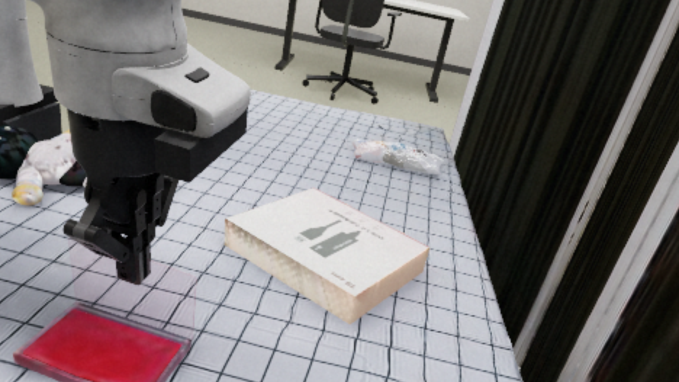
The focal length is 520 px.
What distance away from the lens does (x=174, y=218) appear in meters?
0.712

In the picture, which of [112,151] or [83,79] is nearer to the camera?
[83,79]

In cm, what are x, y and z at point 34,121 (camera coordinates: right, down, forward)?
(-55.3, -12.5, 96.6)

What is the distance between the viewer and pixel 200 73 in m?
0.363

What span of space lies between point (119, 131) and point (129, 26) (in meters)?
0.073

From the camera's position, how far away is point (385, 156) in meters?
1.030

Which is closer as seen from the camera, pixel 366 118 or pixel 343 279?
pixel 343 279

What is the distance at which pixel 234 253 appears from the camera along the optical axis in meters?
0.661

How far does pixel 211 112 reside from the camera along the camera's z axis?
13.36 inches

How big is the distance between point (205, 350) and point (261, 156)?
1.691ft

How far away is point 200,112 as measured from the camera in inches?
13.31

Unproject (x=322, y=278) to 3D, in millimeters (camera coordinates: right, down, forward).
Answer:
(-18, 97, 577)

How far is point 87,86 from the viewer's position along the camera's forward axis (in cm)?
33.8

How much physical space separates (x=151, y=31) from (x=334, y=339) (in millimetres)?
351

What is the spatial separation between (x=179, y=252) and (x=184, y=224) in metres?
0.069

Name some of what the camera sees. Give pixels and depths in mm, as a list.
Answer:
- white snack bag (427, 164): 1015 mm

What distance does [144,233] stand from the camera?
0.453 metres

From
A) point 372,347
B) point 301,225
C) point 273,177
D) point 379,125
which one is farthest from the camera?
point 379,125
